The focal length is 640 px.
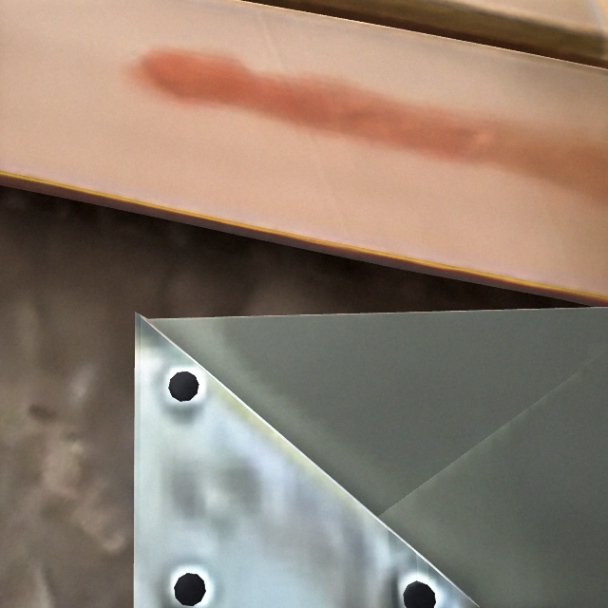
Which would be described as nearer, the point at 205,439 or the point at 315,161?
the point at 205,439

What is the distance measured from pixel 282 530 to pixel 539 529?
3.0 cm

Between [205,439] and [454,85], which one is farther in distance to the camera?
[454,85]

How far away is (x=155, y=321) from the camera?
0.249 feet

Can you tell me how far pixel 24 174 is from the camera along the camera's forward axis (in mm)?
141

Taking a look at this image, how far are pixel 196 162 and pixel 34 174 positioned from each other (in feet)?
0.117

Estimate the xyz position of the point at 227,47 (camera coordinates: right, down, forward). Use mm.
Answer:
(-17, -57, 142)

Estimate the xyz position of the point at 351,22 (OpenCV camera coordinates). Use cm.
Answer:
(1.0, -6.2, 14.1)

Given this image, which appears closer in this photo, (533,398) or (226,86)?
(533,398)

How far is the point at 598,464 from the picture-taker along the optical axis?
7.5 centimetres

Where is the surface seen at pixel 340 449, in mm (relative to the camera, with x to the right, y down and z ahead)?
(4, 17, 74)

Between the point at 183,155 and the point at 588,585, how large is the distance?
4.32 inches

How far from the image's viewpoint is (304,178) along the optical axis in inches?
5.40

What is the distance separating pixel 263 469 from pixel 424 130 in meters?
0.092

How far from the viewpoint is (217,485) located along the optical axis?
6.8cm

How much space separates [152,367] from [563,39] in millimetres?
124

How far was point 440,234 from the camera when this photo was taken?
0.134 meters

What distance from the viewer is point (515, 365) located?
7.6cm

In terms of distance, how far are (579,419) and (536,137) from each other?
3.11 inches

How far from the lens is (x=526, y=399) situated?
75 millimetres

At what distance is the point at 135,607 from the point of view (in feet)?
0.219
